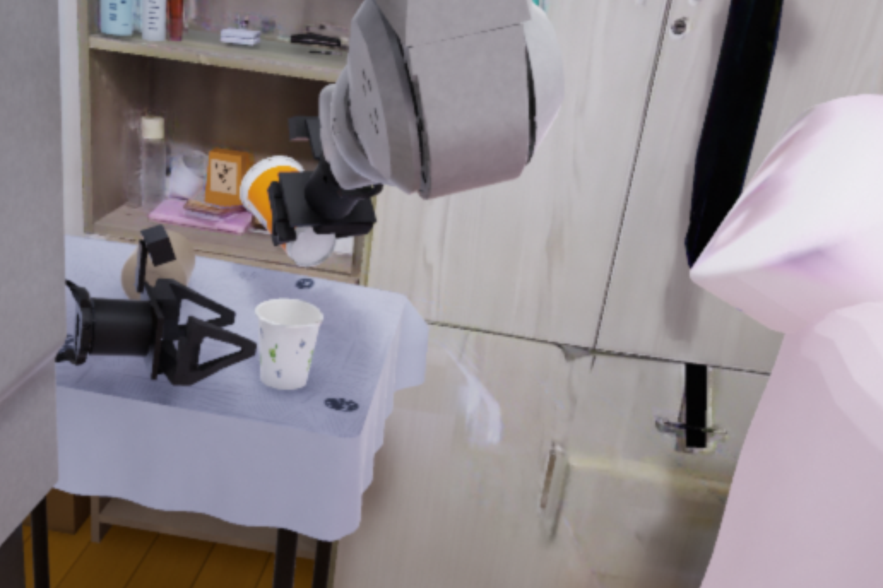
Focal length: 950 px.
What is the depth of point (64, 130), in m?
1.974
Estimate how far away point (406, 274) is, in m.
1.536
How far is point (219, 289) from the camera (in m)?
1.239
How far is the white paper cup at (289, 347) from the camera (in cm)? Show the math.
True size ≈ 10.1 cm
Edge pixels: (289, 299), (289, 389)
Size in the image = 389 - 299 = 90 px
Distance from the camera = focal length · true size / size in the image = 950 · 10.1 / 90 = 106.6 cm
